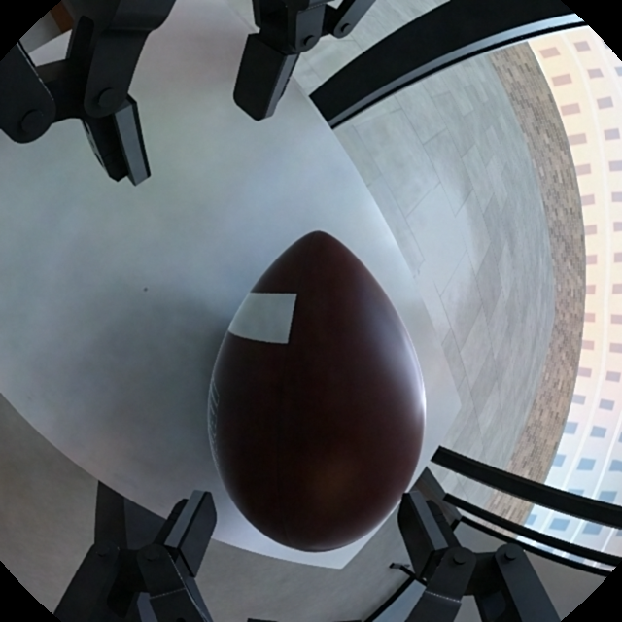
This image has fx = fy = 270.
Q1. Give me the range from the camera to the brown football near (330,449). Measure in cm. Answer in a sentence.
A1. From the viewpoint of this photo, the brown football near (330,449) is 10.9 centimetres away.

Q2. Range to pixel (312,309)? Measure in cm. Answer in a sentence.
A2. Pixel (312,309) appears at a camera distance of 12.8 centimetres.

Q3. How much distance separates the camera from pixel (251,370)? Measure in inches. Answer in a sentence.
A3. Pixel (251,370) lies at roughly 4.9 inches from the camera.

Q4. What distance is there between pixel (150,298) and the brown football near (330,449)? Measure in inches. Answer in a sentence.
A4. Between pixel (150,298) and the brown football near (330,449), the distance is 6.5 inches.

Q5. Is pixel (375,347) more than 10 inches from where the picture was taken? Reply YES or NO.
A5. NO

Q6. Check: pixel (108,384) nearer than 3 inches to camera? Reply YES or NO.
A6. NO

